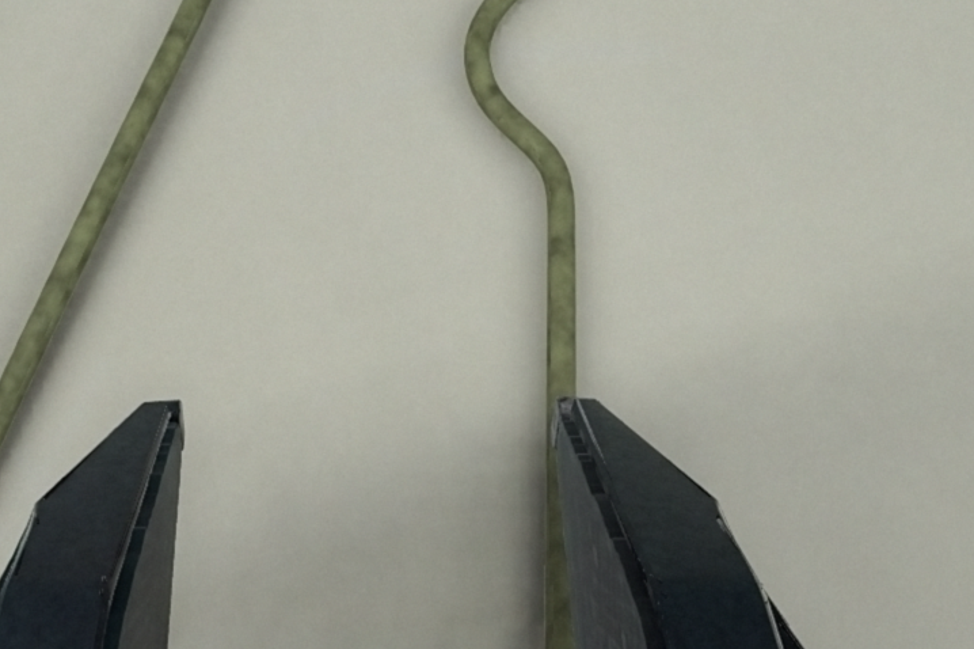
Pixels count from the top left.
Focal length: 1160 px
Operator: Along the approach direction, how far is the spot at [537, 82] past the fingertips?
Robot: 7.9 cm.
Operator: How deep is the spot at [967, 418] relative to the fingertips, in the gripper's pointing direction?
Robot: 3.5 cm.
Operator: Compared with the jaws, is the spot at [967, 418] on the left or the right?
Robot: Right.
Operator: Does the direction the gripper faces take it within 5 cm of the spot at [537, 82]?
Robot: Yes.
